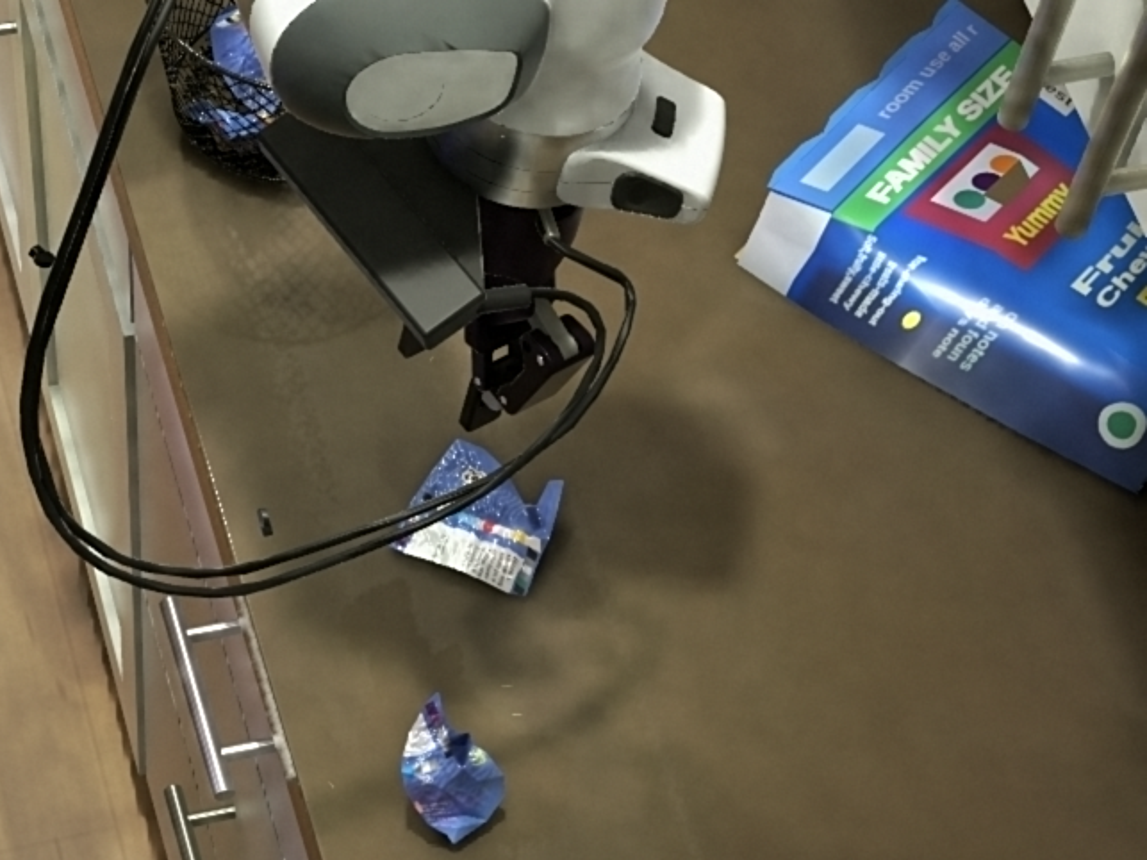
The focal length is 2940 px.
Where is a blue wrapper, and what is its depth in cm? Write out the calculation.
Location: (445, 778)
Opposite edges: (410, 798), (474, 746)
Apparent size = √((474 − 410)² + (798 − 746)²) = 82 px
Physical size ≈ 4.0 cm
Depth = focal length × physical size / apparent size = 2940 × 4.0 / 82 = 143.4 cm
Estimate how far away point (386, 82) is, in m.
1.15
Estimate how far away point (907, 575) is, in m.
1.54
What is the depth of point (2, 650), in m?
2.52
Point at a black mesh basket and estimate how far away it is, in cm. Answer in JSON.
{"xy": [207, 63], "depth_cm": 152.5}
